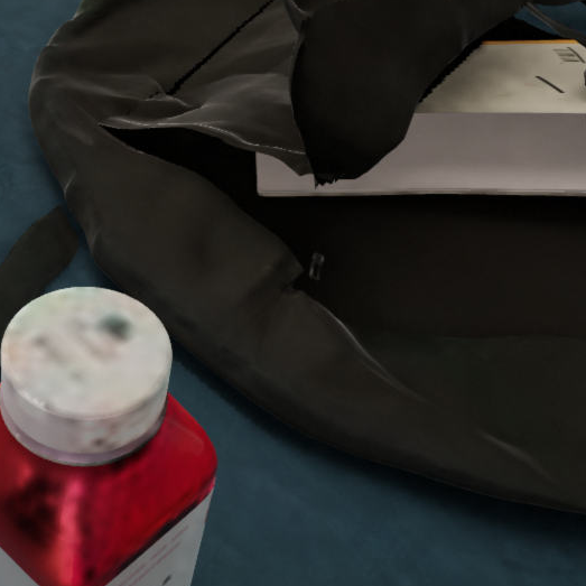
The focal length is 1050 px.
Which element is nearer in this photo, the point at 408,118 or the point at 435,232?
the point at 408,118

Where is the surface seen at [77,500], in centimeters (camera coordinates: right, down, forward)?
(-5.0, 4.8, 24.5)

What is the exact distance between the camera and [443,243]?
1.871 feet

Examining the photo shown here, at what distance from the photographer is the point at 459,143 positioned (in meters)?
0.60

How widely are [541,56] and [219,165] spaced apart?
21.2 cm

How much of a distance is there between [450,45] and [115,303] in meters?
0.26

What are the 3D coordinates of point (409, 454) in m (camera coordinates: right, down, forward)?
(0.049, 0.068, 0.442)

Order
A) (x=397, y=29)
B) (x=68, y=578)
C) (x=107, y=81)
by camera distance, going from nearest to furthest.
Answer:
(x=68, y=578) → (x=397, y=29) → (x=107, y=81)

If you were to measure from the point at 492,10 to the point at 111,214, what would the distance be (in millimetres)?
203

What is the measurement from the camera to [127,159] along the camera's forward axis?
20.13 inches

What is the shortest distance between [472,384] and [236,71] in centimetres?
23.2

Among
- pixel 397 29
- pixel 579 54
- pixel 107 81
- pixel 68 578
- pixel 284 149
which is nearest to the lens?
pixel 68 578

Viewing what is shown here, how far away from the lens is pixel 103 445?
0.783 feet

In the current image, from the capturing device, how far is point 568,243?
0.59m

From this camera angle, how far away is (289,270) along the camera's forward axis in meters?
0.49

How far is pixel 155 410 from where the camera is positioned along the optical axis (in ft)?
0.80

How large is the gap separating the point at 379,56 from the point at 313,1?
0.116 feet

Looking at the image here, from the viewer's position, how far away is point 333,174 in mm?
443

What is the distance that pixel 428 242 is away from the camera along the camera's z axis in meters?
0.57

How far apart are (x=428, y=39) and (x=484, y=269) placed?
0.507ft

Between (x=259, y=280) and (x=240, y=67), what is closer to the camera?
(x=259, y=280)

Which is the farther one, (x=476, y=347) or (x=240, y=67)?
(x=240, y=67)

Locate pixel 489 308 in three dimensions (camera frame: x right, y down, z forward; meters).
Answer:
(0.101, 0.008, 0.543)
